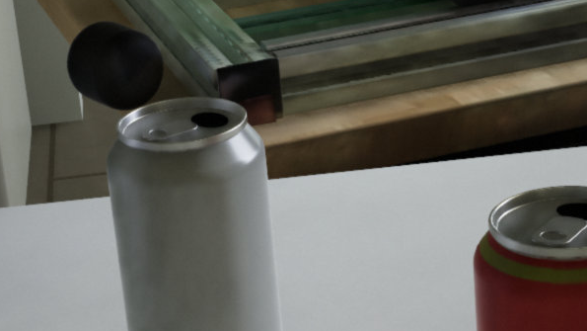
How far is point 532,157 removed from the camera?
39.57 inches

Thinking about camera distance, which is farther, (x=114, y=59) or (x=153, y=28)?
(x=153, y=28)

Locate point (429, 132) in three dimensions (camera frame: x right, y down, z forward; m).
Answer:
(0.081, -0.019, 1.087)

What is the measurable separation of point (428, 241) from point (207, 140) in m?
0.216

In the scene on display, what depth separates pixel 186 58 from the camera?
1.178 m

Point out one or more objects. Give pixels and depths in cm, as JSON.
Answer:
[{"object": "silver soda can", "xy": [175, 199], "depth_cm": 72.9}]

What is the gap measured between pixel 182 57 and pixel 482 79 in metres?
0.198

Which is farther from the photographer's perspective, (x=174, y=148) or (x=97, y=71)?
(x=97, y=71)

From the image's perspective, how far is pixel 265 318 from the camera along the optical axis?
76.5 centimetres

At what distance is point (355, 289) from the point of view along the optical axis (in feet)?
2.858

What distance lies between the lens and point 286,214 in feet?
3.150

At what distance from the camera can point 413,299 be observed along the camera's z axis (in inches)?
33.67

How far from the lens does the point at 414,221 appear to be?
3.078 feet

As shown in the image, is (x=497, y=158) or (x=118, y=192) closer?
(x=118, y=192)

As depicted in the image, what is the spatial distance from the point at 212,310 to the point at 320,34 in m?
0.397

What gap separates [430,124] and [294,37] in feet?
0.334

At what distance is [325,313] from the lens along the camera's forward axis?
850mm

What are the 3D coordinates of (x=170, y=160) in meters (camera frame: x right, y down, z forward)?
(-0.049, -0.002, 0.729)
